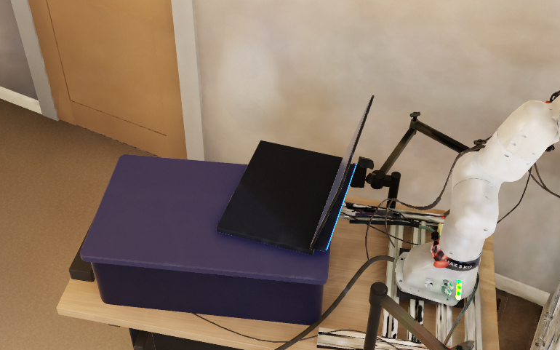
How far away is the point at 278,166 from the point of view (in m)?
2.012

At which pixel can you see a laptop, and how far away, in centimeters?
[279,199], 191.8 centimeters

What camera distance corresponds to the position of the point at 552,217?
8.864ft

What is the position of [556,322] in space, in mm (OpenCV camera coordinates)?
(828, 443, 2144)

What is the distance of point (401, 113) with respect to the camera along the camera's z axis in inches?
107.31

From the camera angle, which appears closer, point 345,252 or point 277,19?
point 345,252

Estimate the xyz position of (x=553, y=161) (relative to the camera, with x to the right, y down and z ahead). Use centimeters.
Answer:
(97.8, -4.7, 254.5)

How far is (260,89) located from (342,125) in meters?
0.384

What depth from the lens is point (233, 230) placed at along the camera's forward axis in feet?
6.027

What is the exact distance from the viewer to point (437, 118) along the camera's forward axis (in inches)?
104.91

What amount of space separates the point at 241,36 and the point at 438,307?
1.443 metres

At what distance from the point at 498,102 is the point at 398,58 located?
387 millimetres

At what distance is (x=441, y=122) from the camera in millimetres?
2667

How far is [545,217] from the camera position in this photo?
2.716m

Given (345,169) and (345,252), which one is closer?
(345,169)

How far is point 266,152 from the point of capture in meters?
2.057

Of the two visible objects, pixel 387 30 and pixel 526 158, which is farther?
pixel 387 30

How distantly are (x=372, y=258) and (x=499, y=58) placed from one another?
88.7cm
